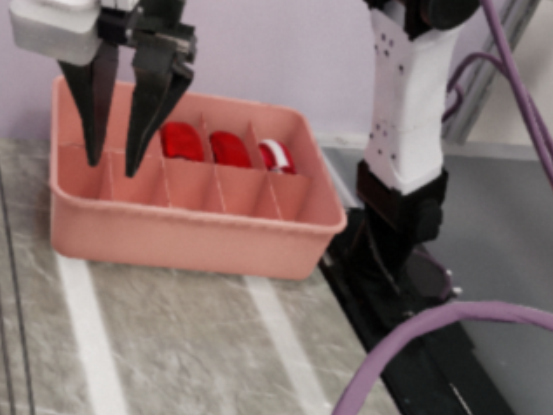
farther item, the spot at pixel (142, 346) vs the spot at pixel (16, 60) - the spot at pixel (16, 60)
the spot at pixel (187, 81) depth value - 55.4 cm
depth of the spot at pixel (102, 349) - 75.2 cm
